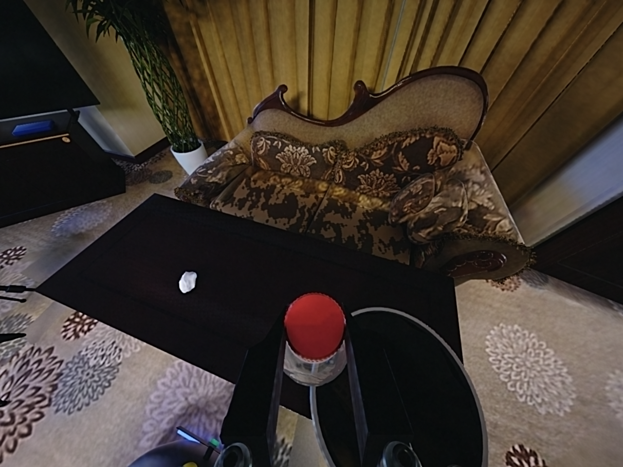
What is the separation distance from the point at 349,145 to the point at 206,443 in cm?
195.7

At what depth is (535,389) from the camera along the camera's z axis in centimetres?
109.6

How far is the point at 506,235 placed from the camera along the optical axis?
2.713ft

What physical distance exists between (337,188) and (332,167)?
16.4 cm

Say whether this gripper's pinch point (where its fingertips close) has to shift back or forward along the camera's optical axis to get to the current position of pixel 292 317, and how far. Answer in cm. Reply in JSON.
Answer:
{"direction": "back", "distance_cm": 2.0}

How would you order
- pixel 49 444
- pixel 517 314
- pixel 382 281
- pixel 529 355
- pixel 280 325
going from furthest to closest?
pixel 517 314, pixel 529 355, pixel 49 444, pixel 382 281, pixel 280 325

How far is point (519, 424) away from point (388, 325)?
4.648 feet

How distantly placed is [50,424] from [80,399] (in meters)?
0.125

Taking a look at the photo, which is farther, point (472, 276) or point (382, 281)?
point (472, 276)

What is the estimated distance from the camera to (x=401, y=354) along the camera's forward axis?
417 millimetres

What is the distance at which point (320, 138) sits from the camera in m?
1.558

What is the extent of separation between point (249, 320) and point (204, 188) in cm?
125.4

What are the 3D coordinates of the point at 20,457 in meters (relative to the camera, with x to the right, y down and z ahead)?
(-1.376, 1.059, 0.911)

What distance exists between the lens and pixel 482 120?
123.1cm

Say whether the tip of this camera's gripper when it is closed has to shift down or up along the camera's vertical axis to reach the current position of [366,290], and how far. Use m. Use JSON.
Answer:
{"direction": "down", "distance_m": 0.131}

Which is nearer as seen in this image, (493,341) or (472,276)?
(472,276)

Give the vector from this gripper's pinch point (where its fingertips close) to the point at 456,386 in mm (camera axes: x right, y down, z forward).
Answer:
(208, 179, 166)

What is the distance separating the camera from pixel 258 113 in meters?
1.624

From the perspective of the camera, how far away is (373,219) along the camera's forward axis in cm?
129.8

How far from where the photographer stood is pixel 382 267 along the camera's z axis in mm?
637

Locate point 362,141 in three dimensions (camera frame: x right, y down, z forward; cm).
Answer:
(39.3, -70.3, 147.7)

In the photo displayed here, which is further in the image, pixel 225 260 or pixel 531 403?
pixel 531 403

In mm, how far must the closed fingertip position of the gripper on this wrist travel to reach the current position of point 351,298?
498

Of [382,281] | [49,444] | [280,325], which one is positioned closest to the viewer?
[280,325]

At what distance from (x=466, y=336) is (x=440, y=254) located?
0.708 metres

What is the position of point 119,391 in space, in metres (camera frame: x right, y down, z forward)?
(-1.059, 0.869, 1.061)

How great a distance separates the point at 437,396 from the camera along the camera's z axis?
0.325 metres
